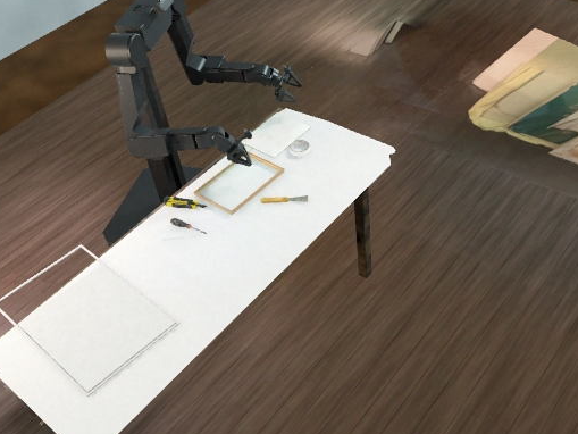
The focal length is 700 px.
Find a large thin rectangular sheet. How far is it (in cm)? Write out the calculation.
Location: (82, 320)
Edge pixels: (45, 355), (121, 277)
Apparent span = sqrt((121 - 45)**2 + (355 - 277)**2) = 109 px
Physical span ~ 38.2 cm
Depth = focal length * physical span / apparent span = 700 * 38.2 / 109 = 245.3 cm
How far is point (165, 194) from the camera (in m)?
3.365
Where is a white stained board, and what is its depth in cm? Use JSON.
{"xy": [270, 131], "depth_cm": 310.1}
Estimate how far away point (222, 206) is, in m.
2.767
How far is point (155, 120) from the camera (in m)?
3.088
